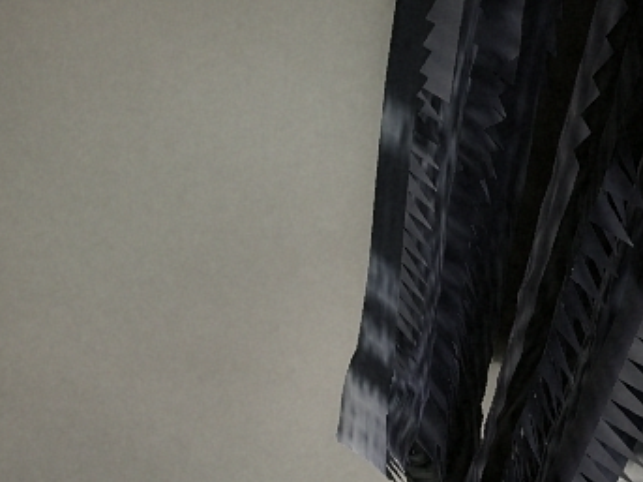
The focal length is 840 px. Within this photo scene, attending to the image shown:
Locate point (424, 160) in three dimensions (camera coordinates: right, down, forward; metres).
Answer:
(0.010, -0.007, 0.078)

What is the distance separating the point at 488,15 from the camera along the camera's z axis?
0.227 feet

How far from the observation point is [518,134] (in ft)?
0.240

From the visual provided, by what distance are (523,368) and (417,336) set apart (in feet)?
0.037

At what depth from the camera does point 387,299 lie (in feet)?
0.282

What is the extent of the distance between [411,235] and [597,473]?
0.029 m

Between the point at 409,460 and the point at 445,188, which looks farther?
the point at 409,460

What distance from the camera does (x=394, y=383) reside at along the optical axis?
9.3 cm

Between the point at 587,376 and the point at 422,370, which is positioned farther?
the point at 422,370

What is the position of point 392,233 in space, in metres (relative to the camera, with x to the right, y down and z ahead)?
(0.007, -0.001, 0.082)

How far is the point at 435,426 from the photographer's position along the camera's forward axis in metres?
0.090

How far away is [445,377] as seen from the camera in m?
0.087

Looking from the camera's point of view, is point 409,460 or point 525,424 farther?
point 409,460

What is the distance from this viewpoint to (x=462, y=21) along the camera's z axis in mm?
68

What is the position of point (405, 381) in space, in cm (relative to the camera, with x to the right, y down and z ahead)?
(0.9, 1.5, 9.1)

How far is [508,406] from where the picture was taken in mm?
85

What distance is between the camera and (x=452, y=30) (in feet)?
0.226
